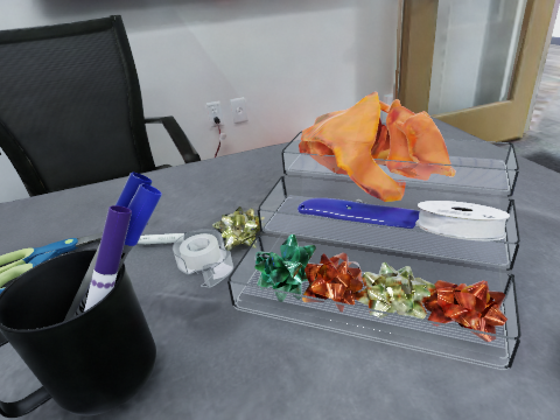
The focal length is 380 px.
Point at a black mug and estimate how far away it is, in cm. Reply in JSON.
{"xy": [100, 341], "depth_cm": 26.0}
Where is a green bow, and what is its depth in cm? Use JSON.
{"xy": [279, 267], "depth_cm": 37.1}
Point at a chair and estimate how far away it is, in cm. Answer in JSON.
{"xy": [42, 119], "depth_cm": 114.7}
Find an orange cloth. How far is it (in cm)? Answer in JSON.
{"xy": [347, 139], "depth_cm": 41.7}
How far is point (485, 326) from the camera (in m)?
0.312
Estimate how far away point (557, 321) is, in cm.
34.2
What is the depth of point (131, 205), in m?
0.264
